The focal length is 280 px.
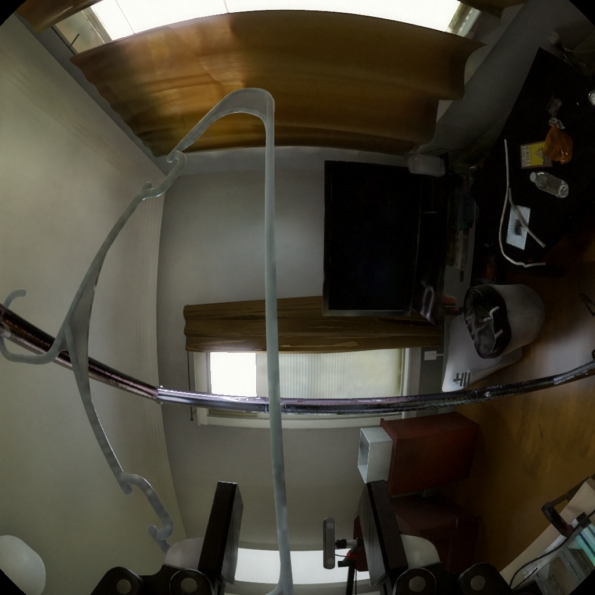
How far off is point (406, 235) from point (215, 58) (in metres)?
1.42

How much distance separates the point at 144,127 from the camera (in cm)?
115.4

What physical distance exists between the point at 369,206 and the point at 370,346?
0.96 m

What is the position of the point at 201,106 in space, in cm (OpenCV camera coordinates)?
(-45.6, -91.0, 105.1)

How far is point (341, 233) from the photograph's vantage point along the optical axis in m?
1.62

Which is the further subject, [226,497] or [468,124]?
[468,124]

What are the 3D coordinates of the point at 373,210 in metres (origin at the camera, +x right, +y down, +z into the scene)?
(0.458, -0.524, 1.564)

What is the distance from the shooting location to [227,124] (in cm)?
119.1

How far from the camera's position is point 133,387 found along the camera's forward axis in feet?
1.03

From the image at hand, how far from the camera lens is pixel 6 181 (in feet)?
2.16

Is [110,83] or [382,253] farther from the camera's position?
[382,253]

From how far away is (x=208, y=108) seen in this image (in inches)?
42.20

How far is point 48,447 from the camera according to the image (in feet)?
2.88

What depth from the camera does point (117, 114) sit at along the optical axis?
1.16 meters

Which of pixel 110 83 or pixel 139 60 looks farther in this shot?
pixel 110 83

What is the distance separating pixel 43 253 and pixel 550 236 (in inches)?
90.65

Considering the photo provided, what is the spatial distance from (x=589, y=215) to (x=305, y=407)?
5.052ft
